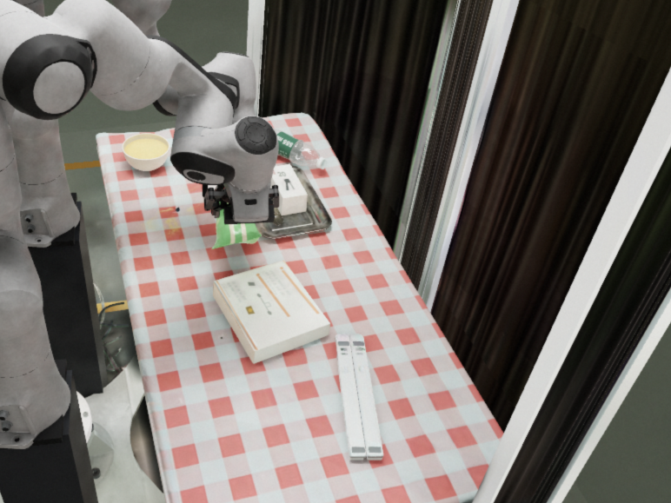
The distance separating the white bowl near <156, 164> and the white folded laptop stand near <350, 354> is roughly 0.71 m.
The distance from the camera to the clear water bottle near <294, 146> comes out to 1.86 m.
Between the white folded laptop stand near <350, 354> and the spot at pixel <31, 438>, the greater distance from the camera belongs to the white folded laptop stand near <350, 354>.
The spot at pixel <263, 308> lies at a distance from the clear water bottle near <294, 146> of about 0.55 m.
The real-world distance between the spot at pixel <31, 438> and the spot at pixel <43, 301> is approximately 0.55 m.
